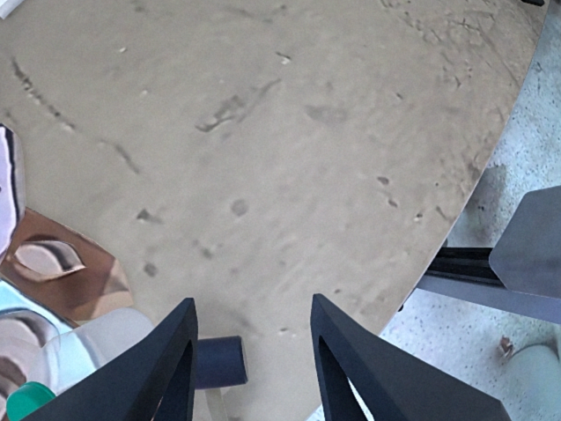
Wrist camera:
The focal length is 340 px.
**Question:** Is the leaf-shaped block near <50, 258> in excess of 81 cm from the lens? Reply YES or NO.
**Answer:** NO

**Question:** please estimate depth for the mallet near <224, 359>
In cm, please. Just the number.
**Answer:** 32

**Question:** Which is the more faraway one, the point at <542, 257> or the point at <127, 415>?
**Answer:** point at <542, 257>

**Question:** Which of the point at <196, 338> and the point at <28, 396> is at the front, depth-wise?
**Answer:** point at <196, 338>

